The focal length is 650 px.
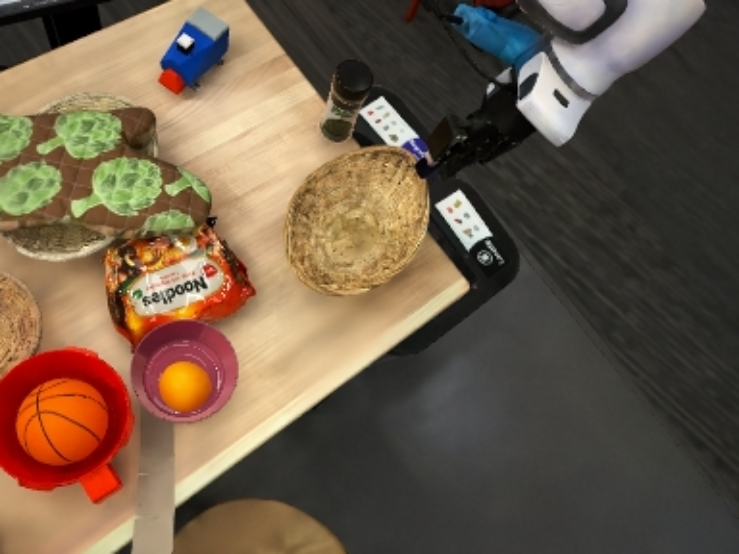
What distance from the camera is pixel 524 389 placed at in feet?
6.44

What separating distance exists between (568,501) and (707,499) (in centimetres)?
44.8

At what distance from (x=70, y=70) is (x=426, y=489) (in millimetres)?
1386

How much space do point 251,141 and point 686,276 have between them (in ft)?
5.98

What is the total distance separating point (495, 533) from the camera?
1.80m

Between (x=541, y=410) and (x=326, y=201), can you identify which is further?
(x=541, y=410)

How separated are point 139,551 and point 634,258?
1.92 m

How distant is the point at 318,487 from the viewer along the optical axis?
1729 millimetres

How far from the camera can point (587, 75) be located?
657 mm

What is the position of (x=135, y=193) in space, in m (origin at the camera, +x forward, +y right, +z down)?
(0.743, -0.270, -0.097)

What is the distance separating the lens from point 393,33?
2.29 meters

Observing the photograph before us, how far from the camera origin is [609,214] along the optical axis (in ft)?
7.38

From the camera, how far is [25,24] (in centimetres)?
197.5

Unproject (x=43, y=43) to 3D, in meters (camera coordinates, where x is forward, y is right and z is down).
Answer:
(1.968, -1.005, -0.721)

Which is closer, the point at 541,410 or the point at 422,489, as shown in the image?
the point at 422,489

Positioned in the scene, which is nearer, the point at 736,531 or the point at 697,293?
the point at 736,531

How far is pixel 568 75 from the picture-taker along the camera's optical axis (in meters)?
0.66
